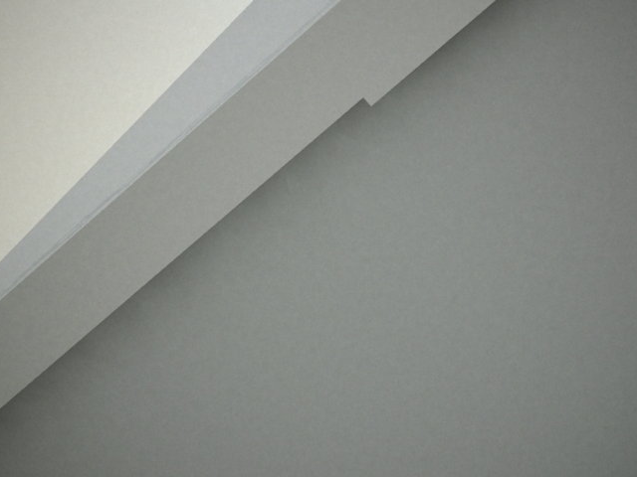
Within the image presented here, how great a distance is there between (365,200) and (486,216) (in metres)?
0.157

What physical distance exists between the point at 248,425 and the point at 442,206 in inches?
16.73

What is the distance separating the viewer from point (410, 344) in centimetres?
329.8

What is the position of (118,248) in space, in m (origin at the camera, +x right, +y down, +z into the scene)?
(-0.261, 0.014, 3.306)

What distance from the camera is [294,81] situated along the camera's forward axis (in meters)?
3.176

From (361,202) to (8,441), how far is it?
24.97 inches

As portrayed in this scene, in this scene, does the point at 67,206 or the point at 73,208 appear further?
the point at 67,206

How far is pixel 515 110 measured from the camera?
3153mm

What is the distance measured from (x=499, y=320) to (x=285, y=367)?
300 millimetres

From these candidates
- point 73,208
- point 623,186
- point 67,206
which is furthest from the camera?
point 67,206

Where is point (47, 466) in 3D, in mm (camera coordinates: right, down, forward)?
(-375, 315, 3490)

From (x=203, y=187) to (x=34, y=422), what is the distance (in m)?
0.457

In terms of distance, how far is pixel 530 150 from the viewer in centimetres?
316.7

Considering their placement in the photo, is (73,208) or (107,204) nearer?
(107,204)

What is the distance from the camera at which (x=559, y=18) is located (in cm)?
309.8

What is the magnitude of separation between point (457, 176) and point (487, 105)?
0.339 ft

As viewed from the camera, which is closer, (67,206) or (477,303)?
(477,303)

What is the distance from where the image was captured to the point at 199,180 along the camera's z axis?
10.658ft

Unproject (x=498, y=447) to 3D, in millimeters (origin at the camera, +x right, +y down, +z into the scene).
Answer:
(236, 276, 3321)

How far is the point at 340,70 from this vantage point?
10.357 feet

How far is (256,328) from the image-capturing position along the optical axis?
3341 mm

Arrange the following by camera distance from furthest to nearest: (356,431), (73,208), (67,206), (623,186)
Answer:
(67,206)
(73,208)
(356,431)
(623,186)

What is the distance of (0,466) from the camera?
350.7cm
